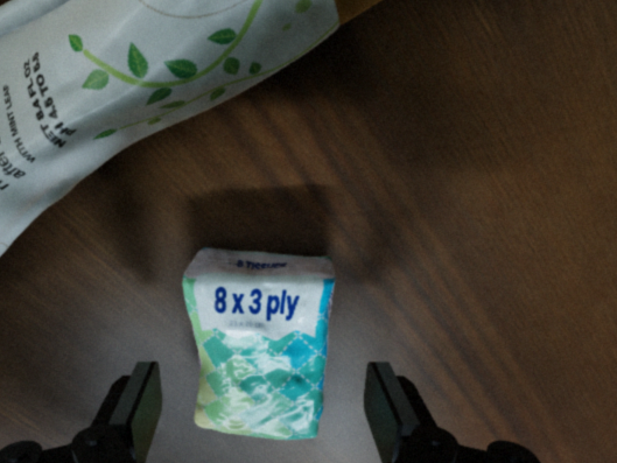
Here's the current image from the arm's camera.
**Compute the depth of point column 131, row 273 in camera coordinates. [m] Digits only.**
0.173

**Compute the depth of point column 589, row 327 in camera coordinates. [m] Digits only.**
0.208

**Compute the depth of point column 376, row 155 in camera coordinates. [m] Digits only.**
0.167

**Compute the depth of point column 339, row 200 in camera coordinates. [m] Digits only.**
0.171

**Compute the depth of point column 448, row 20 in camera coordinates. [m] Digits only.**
0.154

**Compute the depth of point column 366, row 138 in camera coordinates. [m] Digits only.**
0.164

